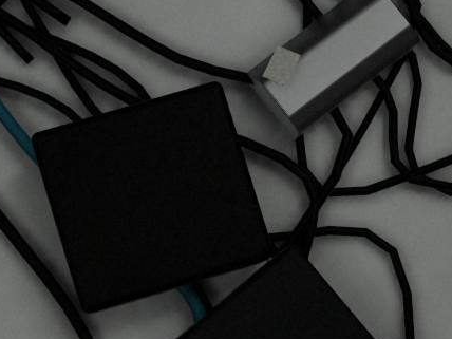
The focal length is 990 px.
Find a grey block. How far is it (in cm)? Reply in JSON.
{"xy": [366, 50], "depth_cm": 62.1}
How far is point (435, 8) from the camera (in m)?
0.654
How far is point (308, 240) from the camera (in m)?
0.621
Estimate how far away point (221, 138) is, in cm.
58.0
